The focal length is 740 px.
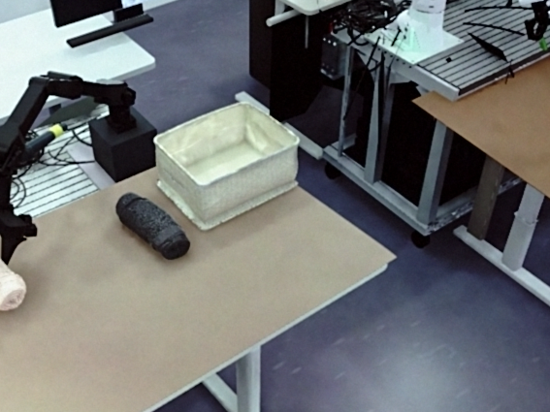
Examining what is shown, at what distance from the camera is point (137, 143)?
1.998 meters

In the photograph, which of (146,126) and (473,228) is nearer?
(146,126)

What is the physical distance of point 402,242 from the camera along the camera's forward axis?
2985mm

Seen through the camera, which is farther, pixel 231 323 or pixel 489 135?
pixel 489 135

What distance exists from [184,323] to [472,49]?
1.622m

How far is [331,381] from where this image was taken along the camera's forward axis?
8.156 ft

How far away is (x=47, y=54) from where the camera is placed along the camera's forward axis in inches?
102.14

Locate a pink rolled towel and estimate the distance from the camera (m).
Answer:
(8, 287), 1.451 m

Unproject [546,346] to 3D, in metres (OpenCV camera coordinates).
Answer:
(0.923, 0.480, 2.623)

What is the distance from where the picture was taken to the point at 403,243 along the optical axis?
2981mm

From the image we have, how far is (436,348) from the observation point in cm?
260.1

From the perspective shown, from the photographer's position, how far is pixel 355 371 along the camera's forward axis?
99.14 inches

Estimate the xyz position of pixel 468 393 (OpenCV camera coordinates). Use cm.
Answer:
(62.2, 60.7, 247.1)

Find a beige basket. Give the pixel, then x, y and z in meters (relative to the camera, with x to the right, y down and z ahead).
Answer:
(231, 180), at (-0.099, -0.057, 1.670)

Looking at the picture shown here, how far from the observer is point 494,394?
2.472 metres

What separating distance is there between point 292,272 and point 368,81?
1.477 m

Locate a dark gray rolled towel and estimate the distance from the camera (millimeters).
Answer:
(155, 224), 1623 millimeters

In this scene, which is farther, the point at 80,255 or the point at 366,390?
the point at 366,390

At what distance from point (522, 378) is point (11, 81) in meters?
1.970

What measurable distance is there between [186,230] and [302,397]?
964 mm
